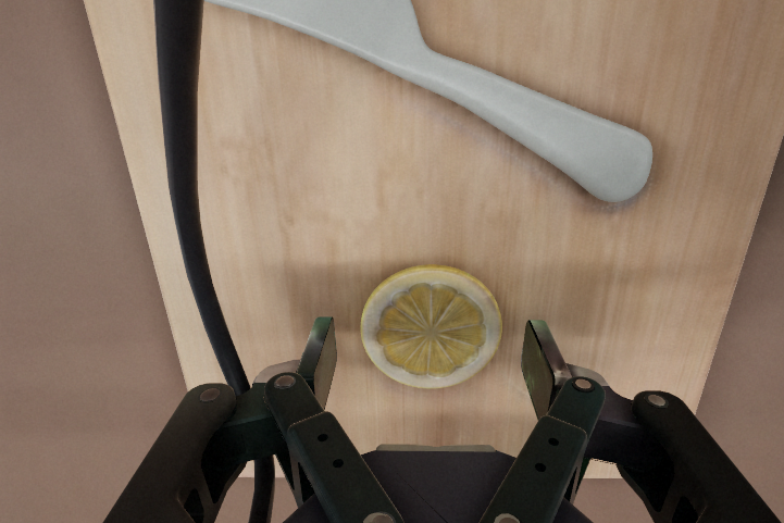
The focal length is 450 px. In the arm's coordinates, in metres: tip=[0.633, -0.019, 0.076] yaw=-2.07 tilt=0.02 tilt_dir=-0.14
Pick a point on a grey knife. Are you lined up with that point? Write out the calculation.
Grey knife: at (349, 22)
Where the gripper would land: (425, 319)
Gap right in the picture ≈ -0.025 m
Gap up in the picture ≈ 0.109 m
Picture right, in the arm's axes = (cos(yaw), sin(yaw)) = (cos(-2.07), sin(-2.07)) = (-0.479, -0.878)
Picture up, in the arm's axes = (-sin(yaw), cos(yaw)) = (0.878, -0.479)
Move = gap right × picture right + gap up × picture up = -0.025 × (-0.479, -0.878) + 0.109 × (0.878, -0.479) = (0.108, -0.030) m
Goal = tip + move = (0.633, -0.019) + (0.108, -0.030) = (0.741, -0.049) m
Distance to move = √(0.108² + (-0.030)²) = 0.112 m
Lined up (within 0.02 m)? 0.112 ≥ 0.02, so no
